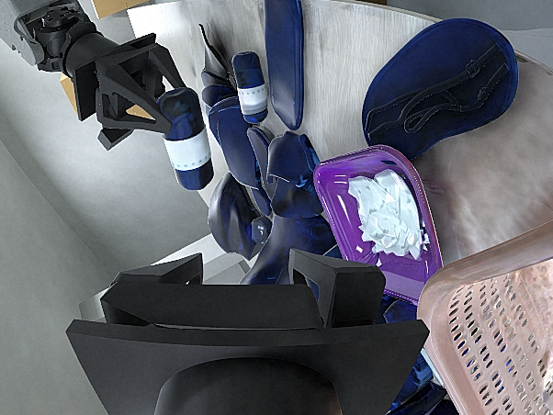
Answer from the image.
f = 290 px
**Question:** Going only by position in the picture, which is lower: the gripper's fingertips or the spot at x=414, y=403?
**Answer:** the spot at x=414, y=403

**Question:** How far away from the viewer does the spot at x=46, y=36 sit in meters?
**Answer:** 0.222 m

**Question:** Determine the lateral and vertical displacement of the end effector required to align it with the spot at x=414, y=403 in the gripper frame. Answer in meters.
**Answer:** right by 0.278 m and down by 0.317 m

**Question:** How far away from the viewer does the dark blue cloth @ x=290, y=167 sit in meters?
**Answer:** 0.430 m

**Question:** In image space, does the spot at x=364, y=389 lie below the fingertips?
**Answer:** yes

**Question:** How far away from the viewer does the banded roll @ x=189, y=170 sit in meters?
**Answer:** 0.269 m

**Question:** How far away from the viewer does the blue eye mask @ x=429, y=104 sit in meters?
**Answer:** 0.193 m

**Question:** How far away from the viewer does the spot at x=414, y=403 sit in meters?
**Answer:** 0.362 m

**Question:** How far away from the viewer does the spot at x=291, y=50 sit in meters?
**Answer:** 0.318 m

